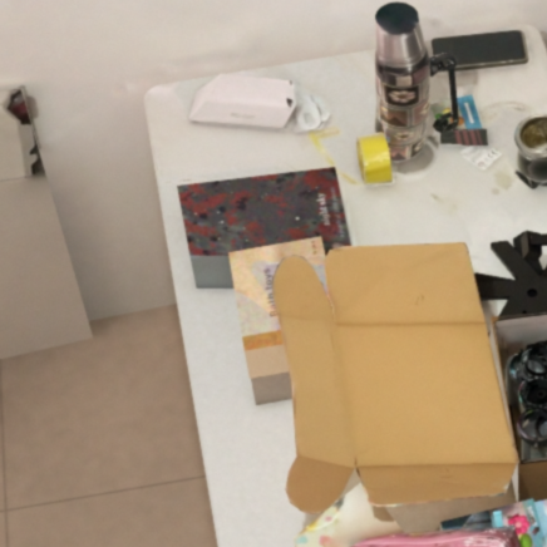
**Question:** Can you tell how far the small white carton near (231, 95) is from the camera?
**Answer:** 3.37 m

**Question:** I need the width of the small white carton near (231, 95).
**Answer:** 0.09 m

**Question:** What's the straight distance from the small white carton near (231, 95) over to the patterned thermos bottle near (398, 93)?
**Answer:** 0.36 m

